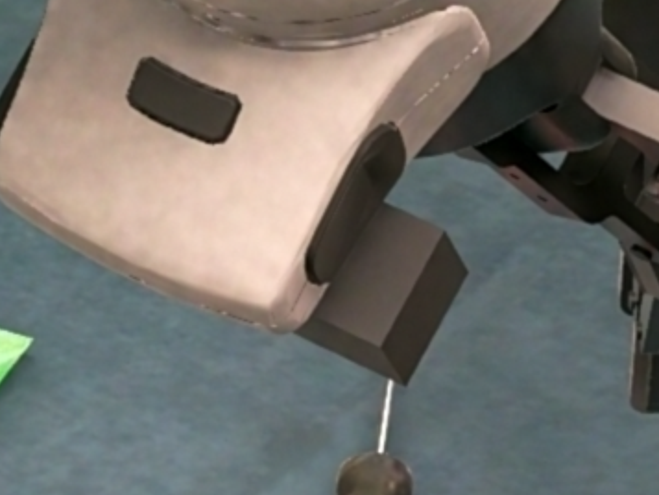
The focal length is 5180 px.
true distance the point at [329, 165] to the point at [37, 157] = 5.6cm.
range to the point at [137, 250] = 93.7cm.
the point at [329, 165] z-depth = 92.5cm.
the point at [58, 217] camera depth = 94.3cm.
